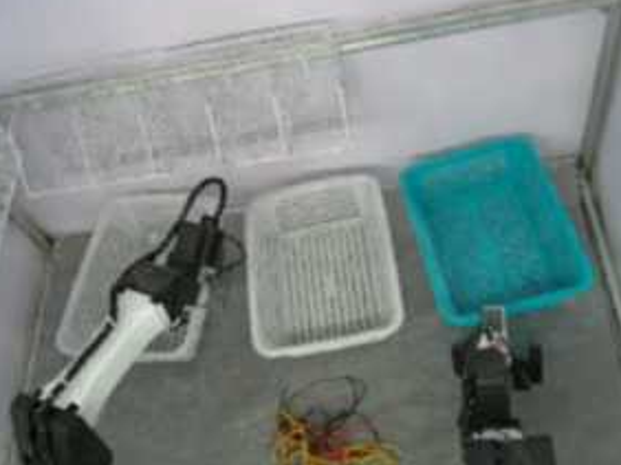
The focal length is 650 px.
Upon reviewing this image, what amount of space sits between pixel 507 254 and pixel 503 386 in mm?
394

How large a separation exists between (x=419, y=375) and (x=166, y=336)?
0.502 m

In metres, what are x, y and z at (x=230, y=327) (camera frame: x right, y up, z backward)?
(-0.156, -0.186, -1.266)

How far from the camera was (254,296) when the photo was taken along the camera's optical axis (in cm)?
116.5

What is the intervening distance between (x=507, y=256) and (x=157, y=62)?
709mm

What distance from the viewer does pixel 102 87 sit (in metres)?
1.127

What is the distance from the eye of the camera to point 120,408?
1223 mm

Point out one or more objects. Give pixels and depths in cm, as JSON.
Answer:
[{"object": "teal plastic basket", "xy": [408, 179], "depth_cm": 124.7}, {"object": "white plastic basket", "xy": [265, 210], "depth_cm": 130.2}]

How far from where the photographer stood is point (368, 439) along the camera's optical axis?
107.9 centimetres

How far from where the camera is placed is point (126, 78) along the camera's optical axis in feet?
3.667

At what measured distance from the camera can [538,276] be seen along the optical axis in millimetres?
1172

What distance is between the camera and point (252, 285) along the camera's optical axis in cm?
117.9

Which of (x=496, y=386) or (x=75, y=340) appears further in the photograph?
(x=75, y=340)

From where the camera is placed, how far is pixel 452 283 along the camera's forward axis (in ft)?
3.949

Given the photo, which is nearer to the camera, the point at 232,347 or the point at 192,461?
the point at 192,461

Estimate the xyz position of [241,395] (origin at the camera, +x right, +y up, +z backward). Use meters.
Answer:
(-0.127, -0.300, -1.180)

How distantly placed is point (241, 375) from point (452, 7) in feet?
2.399

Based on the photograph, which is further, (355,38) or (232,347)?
(232,347)
